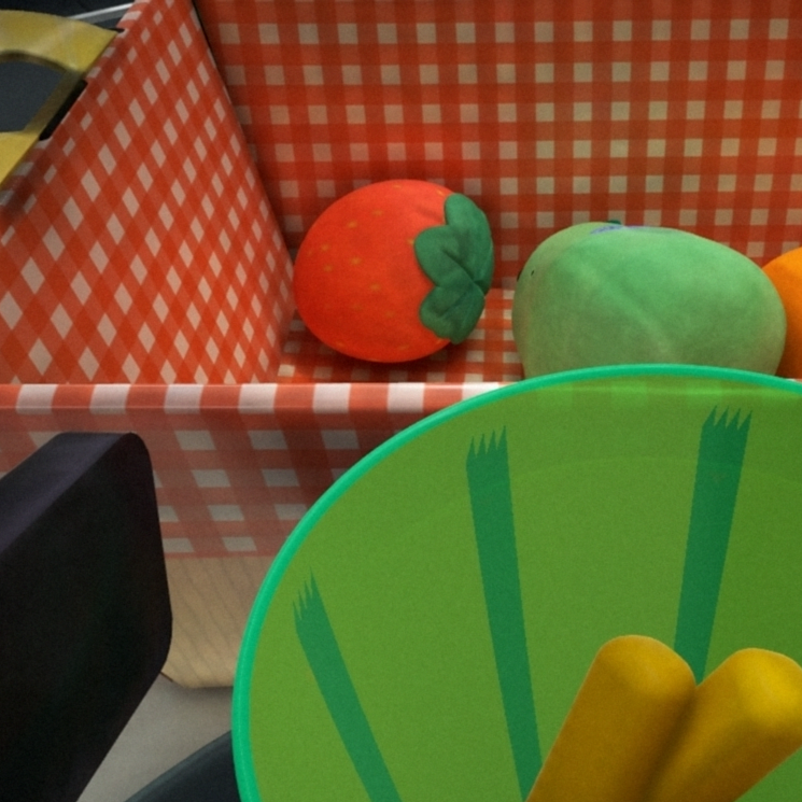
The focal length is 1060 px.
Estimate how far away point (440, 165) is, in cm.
30.5
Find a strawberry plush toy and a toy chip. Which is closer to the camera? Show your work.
Strawberry plush toy: at (392, 258), depth ≈ 27.1 cm
Toy chip: at (699, 779), depth ≈ 13.1 cm
Depths: 13.1 < 27.1
Closer: toy chip
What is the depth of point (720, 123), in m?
0.300
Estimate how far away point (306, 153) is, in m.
0.302
